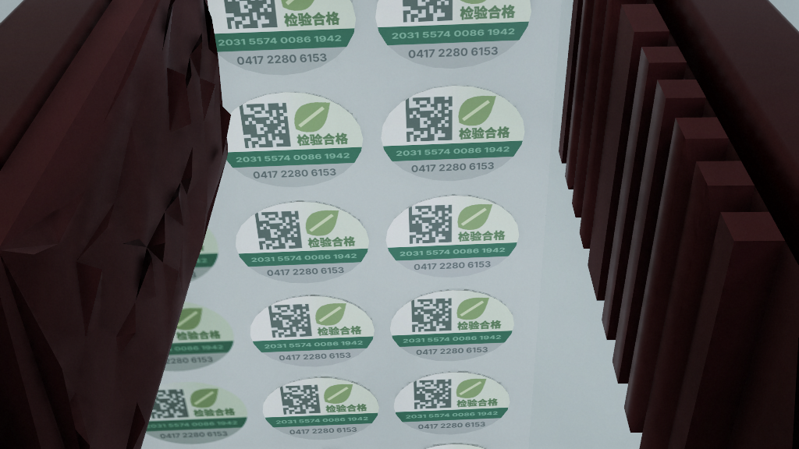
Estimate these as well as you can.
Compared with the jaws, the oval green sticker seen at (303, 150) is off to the left.
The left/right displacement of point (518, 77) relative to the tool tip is 19 mm right.
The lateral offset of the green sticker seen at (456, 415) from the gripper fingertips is 12 mm right.
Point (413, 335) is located 108 mm from the end effector's fingertips.
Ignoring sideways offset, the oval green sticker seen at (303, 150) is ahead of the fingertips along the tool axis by 61 mm.
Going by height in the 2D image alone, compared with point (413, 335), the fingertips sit higher.
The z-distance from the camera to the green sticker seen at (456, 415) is 191 mm.
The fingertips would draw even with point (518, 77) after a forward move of 62 mm.
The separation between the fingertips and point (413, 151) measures 78 mm.
